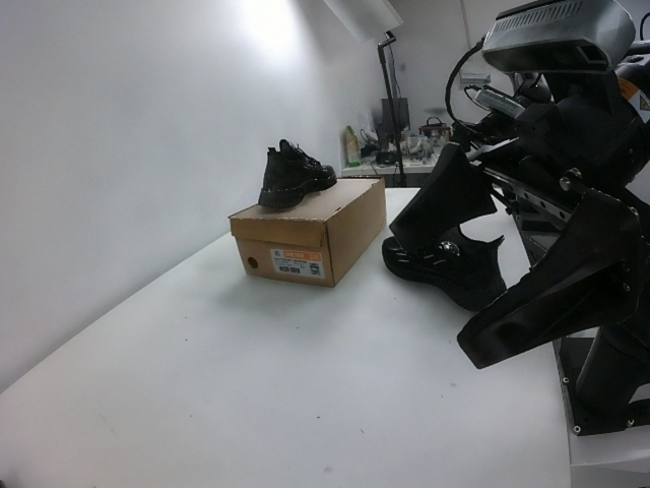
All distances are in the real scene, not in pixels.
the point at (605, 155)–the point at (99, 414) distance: 54.4 cm
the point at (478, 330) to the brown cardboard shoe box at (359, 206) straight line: 52.1 cm
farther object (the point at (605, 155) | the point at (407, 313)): the point at (407, 313)
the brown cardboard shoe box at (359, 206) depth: 60.5 cm
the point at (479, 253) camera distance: 39.2 cm
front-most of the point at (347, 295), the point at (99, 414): the point at (99, 414)
